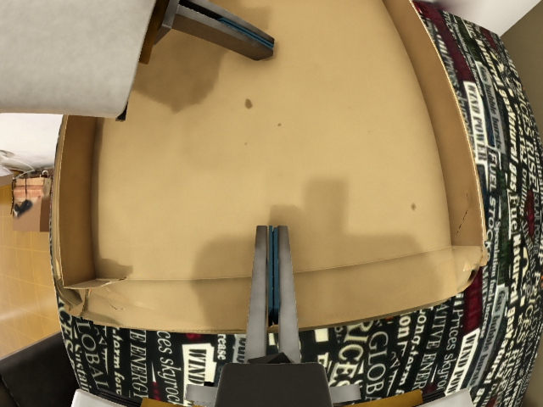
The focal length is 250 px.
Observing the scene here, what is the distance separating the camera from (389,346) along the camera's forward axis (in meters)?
0.211

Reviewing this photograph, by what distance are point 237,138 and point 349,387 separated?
0.166 metres

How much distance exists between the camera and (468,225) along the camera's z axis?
0.487 feet

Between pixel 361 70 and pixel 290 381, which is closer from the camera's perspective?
pixel 290 381

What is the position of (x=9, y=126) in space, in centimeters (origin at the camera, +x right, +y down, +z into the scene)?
(-92.6, -27.2, 49.2)

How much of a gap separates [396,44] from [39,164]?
1.625m

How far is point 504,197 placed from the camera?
22.7 cm

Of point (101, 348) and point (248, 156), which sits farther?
point (101, 348)

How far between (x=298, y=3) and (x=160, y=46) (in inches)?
5.66

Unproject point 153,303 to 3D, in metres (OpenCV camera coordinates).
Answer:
(-0.090, 0.077, 0.165)

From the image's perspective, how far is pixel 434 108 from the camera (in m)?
0.173

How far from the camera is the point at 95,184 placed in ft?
0.571

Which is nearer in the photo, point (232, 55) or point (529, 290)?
point (232, 55)

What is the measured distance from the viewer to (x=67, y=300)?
0.501 feet

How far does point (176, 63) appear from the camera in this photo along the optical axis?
18.6cm

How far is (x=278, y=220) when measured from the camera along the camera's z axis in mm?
172

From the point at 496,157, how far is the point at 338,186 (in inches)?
10.47
